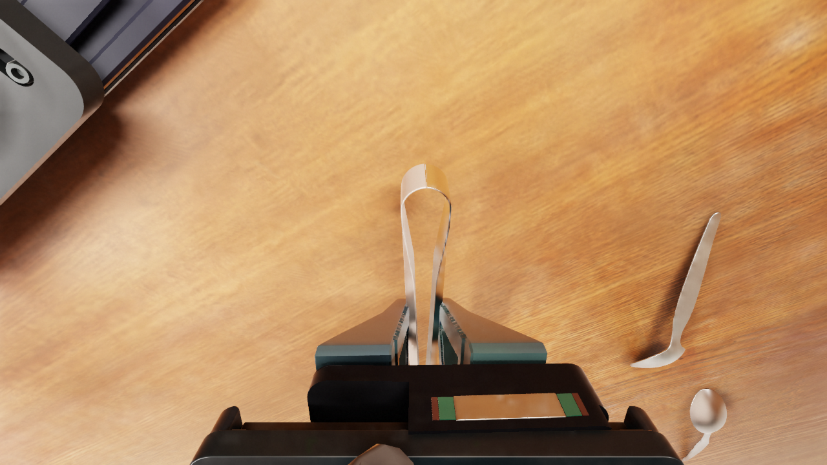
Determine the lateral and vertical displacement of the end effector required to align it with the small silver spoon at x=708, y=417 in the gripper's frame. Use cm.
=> 22.3 centimeters to the right, 14.5 centimeters down
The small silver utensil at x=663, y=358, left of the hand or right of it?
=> Right
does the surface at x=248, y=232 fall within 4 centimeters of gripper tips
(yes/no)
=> No
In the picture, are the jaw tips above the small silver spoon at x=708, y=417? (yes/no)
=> Yes
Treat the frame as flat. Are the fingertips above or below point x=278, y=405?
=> Above
